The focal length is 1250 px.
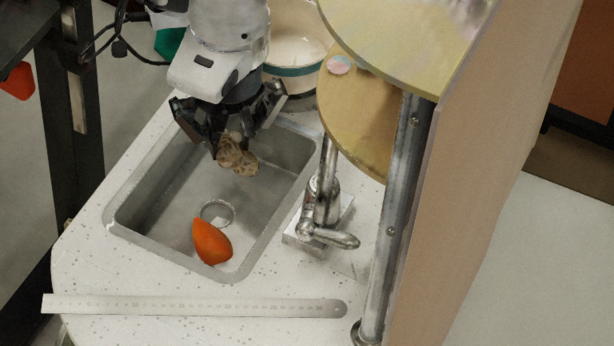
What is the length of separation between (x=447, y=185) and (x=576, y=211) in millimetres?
1036

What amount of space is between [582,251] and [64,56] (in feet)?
3.49

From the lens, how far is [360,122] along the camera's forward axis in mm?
1213

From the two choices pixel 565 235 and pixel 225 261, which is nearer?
pixel 225 261

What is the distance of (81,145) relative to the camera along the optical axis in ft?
5.98

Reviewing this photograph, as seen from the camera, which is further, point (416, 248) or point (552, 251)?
point (552, 251)

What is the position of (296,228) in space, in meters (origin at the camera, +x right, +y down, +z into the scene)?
(-0.012, 0.061, 1.376)

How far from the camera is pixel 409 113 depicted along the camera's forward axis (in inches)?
41.78

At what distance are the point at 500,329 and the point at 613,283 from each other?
0.23 meters

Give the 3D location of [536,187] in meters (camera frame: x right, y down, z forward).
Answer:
(0.414, 0.025, 2.242)

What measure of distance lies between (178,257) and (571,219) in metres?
1.01

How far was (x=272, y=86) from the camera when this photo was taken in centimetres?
143.9

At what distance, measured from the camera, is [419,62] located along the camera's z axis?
102.3cm

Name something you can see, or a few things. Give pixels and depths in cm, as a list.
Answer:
- faucet (326, 190): 125.8 cm
- orange toy carrot (215, 240): 147.1 cm
- metal ruler (273, 305): 136.3 cm
- tap lever (309, 228): 137.0 cm
- leopard print toy (241, 166): 148.5 cm

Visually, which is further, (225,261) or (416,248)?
(225,261)

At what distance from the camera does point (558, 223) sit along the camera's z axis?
86.37 inches

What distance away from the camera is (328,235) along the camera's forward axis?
1.36 meters

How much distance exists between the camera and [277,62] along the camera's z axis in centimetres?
156.8
